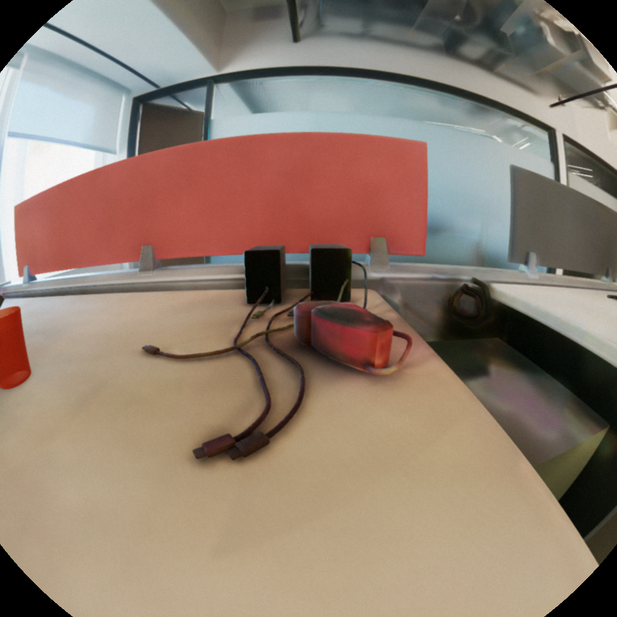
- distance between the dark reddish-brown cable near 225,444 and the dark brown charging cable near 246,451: 1.5 centimeters
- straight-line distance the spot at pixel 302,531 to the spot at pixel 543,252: 97.7 centimeters
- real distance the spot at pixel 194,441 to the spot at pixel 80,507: 9.5 centimeters
